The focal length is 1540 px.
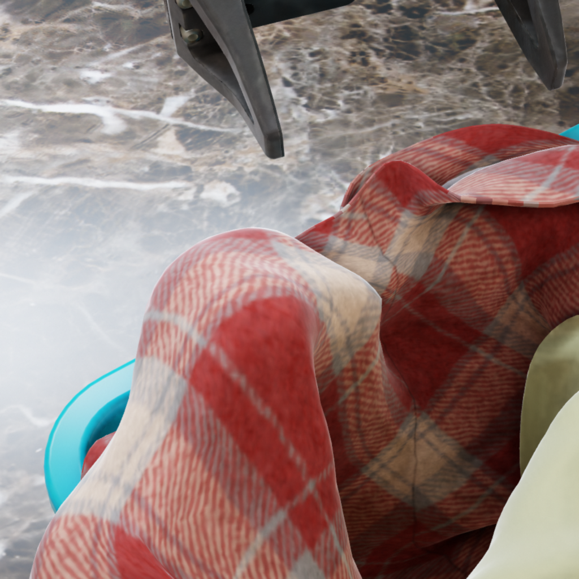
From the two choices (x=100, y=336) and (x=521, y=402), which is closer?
(x=521, y=402)

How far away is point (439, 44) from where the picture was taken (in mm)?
713

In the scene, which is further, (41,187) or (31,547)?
(41,187)

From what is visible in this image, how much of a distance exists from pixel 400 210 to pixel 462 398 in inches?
3.17

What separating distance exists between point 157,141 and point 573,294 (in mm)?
237

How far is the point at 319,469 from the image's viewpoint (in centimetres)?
40.9

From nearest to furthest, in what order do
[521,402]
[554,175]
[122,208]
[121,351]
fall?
1. [554,175]
2. [521,402]
3. [121,351]
4. [122,208]

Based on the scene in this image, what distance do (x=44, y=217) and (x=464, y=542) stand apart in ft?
0.765

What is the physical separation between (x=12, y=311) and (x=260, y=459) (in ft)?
0.842

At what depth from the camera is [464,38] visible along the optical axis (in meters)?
0.715

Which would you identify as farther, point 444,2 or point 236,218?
point 444,2

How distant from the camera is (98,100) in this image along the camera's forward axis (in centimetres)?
69.9

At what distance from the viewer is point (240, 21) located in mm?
500

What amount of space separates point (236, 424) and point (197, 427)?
10 millimetres

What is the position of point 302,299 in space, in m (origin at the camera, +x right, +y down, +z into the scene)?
(0.004, 0.003, 0.417)

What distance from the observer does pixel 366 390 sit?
0.479 m

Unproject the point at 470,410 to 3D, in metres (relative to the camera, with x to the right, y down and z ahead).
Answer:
(0.064, 0.043, 0.543)

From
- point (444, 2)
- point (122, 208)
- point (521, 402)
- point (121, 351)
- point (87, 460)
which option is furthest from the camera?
point (444, 2)

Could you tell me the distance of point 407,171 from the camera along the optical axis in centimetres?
50.0

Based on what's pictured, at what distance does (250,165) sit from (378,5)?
0.114m

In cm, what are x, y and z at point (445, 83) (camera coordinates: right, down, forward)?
(7.1, -9.4, 69.9)

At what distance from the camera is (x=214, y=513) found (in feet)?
1.317

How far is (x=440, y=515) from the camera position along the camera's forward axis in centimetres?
53.8
